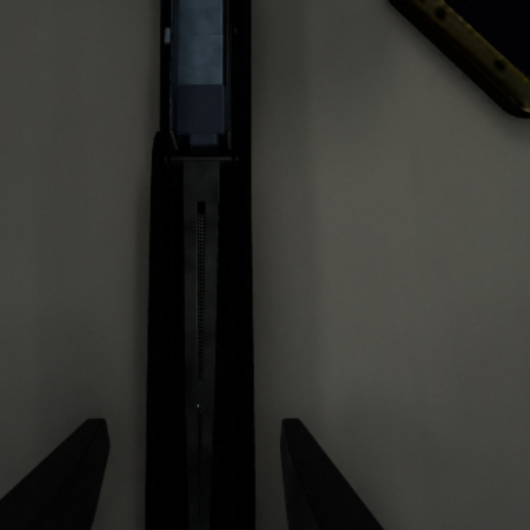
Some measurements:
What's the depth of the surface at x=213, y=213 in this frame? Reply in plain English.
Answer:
It's about 100mm away.
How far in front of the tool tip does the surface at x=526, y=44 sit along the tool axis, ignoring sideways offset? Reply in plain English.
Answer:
The surface at x=526, y=44: 73mm.
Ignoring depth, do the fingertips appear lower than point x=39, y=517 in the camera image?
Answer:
No.
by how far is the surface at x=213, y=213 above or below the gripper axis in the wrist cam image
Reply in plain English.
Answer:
The surface at x=213, y=213 is 48mm up.
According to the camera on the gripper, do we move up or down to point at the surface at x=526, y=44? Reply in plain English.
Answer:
Should be up.
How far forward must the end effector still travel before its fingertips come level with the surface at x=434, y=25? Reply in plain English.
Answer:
Roughly 86mm.
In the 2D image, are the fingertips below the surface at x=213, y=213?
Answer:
Yes.
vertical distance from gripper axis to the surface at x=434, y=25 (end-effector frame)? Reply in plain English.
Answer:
101mm up in the wrist view.
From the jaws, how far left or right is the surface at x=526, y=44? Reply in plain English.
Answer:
I'd say 106mm to the right.
